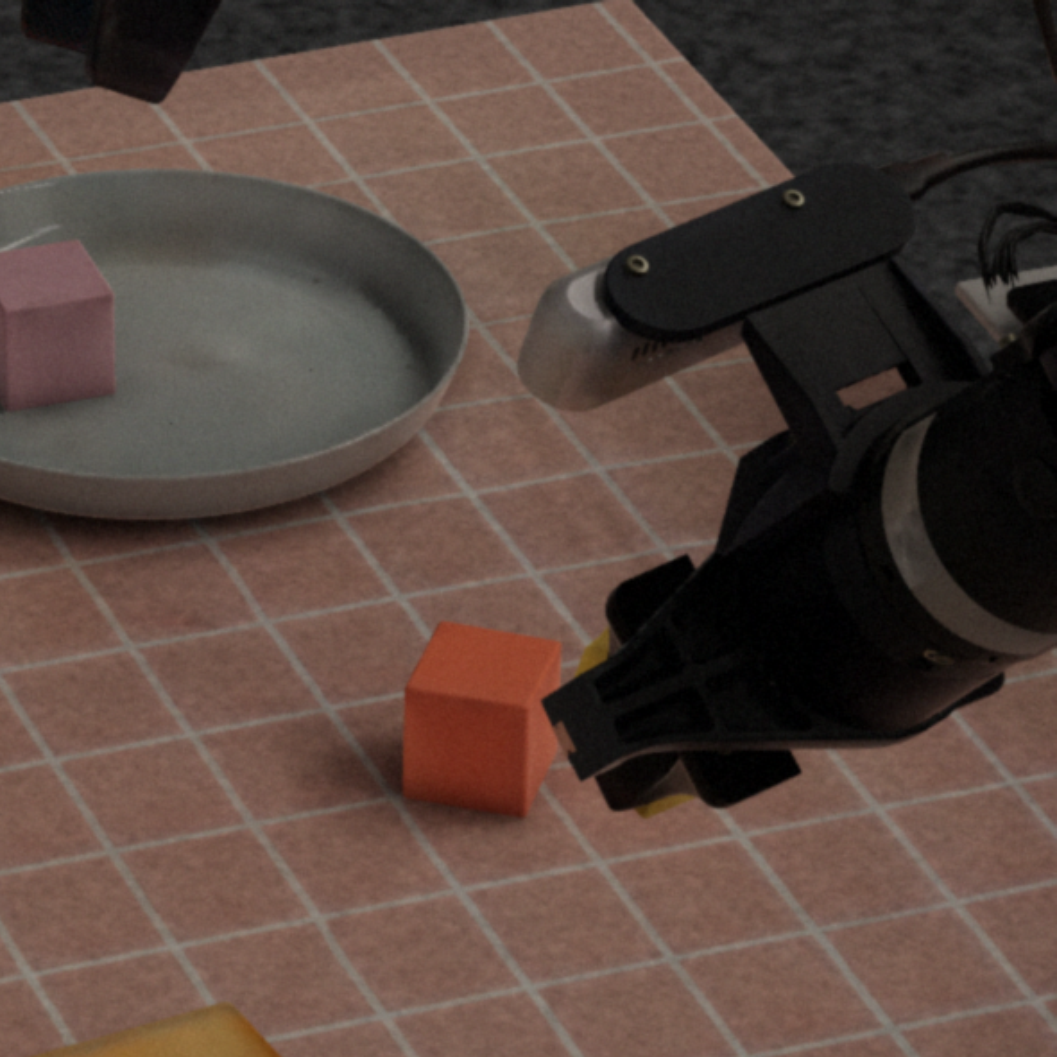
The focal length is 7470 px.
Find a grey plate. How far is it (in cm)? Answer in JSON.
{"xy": [317, 386], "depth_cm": 213.1}
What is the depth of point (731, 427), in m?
2.12
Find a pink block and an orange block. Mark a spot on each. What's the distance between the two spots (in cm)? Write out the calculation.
Pink block: at (20, 344), depth ≈ 211.2 cm
Orange block: at (472, 728), depth ≈ 193.4 cm
Difference in the image plane ≈ 15.6 cm
Depth difference = 211.2 - 193.4 = 17.8 cm
Total distance = sqrt(difference in the image plane^2 + depth difference^2) = sqrt(15.6^2 + 17.8^2) = 23.7 cm
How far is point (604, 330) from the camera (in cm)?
156.6
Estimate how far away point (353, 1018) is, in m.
1.87
